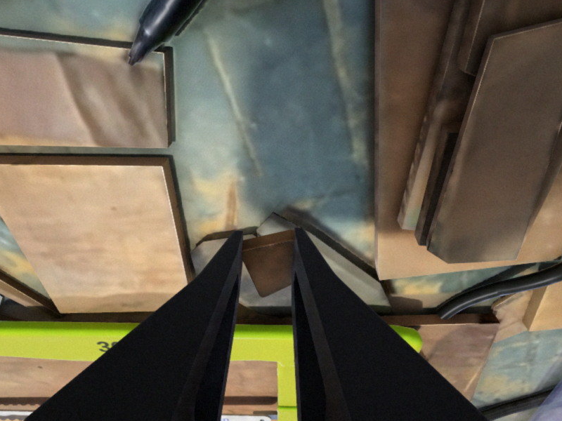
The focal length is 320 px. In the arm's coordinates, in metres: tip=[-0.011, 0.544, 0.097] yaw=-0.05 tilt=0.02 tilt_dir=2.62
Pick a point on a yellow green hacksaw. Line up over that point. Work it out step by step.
Yellow green hacksaw: pixel (43, 339)
Spot straight below the gripper: (271, 185)
Error right in the picture ~ -0.119 m
Error up in the picture ~ -0.095 m
Picture right, in the arm's axes = (cos(yaw), sin(yaw)) = (cos(-0.05), sin(-0.05)) = (0.999, -0.050)
Picture up, in the arm's axes = (-sin(yaw), cos(yaw)) = (0.050, 0.999)
Move = error right * picture right + error up * picture up = -0.119 * (0.999, -0.050) + (-0.095) * (0.050, 0.999) = (-0.124, -0.089) m
New position = tip + move = (-0.011, 0.544) + (-0.124, -0.089) = (-0.135, 0.455) m
Distance to move = sqrt((-0.124)**2 + (-0.089)**2) = 0.153 m
Already lined up (within 0.02 m)? 0.153 >= 0.02, so no
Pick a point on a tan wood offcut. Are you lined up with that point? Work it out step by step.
Tan wood offcut: pixel (82, 243)
Spot straight below the gripper: (271, 185)
Error right in the picture ~ -0.091 m
Error up in the picture ~ -0.035 m
Picture right, in the arm's axes = (cos(yaw), sin(yaw)) = (cos(-0.05), sin(-0.05)) = (0.999, -0.050)
Picture up, in the arm's axes = (-sin(yaw), cos(yaw)) = (0.050, 0.999)
Move = error right * picture right + error up * picture up = -0.091 * (0.999, -0.050) + (-0.035) * (0.050, 0.999) = (-0.093, -0.030) m
New position = tip + move = (-0.011, 0.544) + (-0.093, -0.030) = (-0.104, 0.514) m
Distance to move = sqrt((-0.093)**2 + (-0.030)**2) = 0.098 m
Lined up (within 0.02 m)? 0.098 >= 0.02, so no
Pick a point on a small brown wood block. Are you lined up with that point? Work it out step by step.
Small brown wood block: pixel (81, 93)
Spot straight below the gripper: (271, 185)
Error right in the picture ~ -0.074 m
Error up in the picture ~ 0.041 m
Picture right, in the arm's axes = (cos(yaw), sin(yaw)) = (cos(-0.05), sin(-0.05)) = (0.999, -0.050)
Picture up, in the arm's axes = (-sin(yaw), cos(yaw)) = (0.050, 0.999)
Move = error right * picture right + error up * picture up = -0.074 * (0.999, -0.050) + 0.041 * (0.050, 0.999) = (-0.072, 0.045) m
New position = tip + move = (-0.011, 0.544) + (-0.072, 0.045) = (-0.083, 0.589) m
Distance to move = sqrt((-0.072)**2 + 0.045**2) = 0.085 m
Lined up (within 0.02 m)? 0.085 >= 0.02, so no
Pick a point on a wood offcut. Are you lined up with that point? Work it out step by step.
Wood offcut: pixel (528, 113)
Spot straight below the gripper: (271, 185)
Error right in the picture ~ 0.080 m
Error up in the picture ~ 0.052 m
Picture right, in the arm's axes = (cos(yaw), sin(yaw)) = (cos(-0.05), sin(-0.05)) = (0.999, -0.050)
Picture up, in the arm's axes = (-sin(yaw), cos(yaw)) = (0.050, 0.999)
Move = error right * picture right + error up * picture up = 0.080 * (0.999, -0.050) + 0.052 * (0.050, 0.999) = (0.083, 0.048) m
New position = tip + move = (-0.011, 0.544) + (0.083, 0.048) = (0.072, 0.592) m
Distance to move = sqrt(0.083**2 + 0.048**2) = 0.096 m
Lined up (within 0.02 m)? 0.096 >= 0.02, so no
